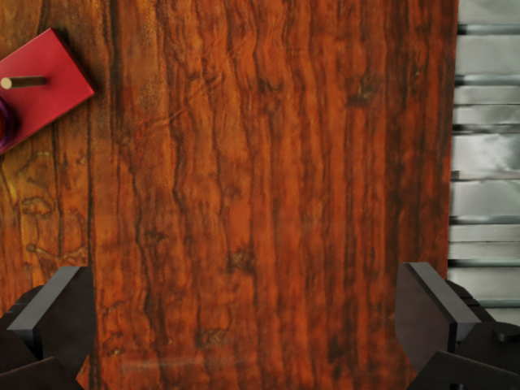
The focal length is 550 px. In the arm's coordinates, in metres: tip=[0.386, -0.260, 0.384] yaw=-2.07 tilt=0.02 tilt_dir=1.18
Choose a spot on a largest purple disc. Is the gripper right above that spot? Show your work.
Largest purple disc: pixel (10, 121)
Spot straight below the gripper: (250, 133)
Offset right in the image ≈ -0.189 m
Offset up in the image ≈ 0.011 m
Image right, in the arm's axes = (cos(yaw), sin(yaw)) = (cos(-2.07), sin(-2.07)) = (-0.479, -0.878)
Image up, in the arm's axes = (-sin(yaw), cos(yaw)) = (0.878, -0.479)
Move = offset right · image right + offset up · image up = -0.189 · (-0.479, -0.878) + 0.011 · (0.878, -0.479) = (0.100, 0.161) m
Goal = tip + move = (0.386, -0.260) + (0.100, 0.161) = (0.486, -0.099) m
Length of the move = √(0.100² + 0.161²) = 0.190 m
Lined up (within 0.02 m)? 0.190 ≥ 0.02, so no
